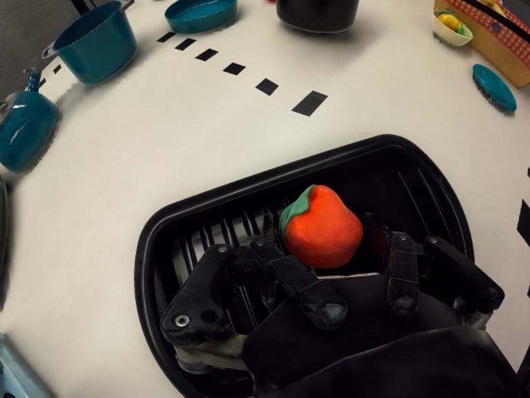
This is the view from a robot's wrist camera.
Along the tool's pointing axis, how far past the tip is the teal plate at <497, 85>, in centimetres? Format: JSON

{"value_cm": 14.5}

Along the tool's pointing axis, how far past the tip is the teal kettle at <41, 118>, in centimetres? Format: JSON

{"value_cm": 6.9}

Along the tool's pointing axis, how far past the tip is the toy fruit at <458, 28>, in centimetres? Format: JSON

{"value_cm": 16.5}

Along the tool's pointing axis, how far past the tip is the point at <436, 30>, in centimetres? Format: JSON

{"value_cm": 20.0}

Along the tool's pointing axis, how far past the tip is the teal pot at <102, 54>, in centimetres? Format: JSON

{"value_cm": 11.0}

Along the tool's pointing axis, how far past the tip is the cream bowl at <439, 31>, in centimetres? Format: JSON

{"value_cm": 19.3}

